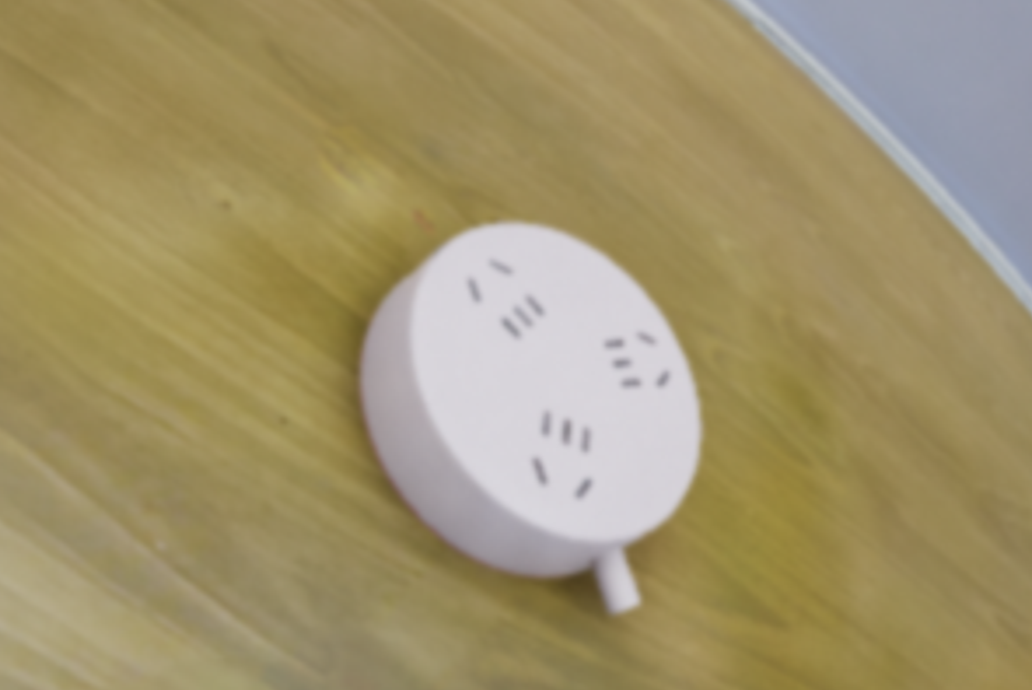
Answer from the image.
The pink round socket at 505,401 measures 102 millimeters across.
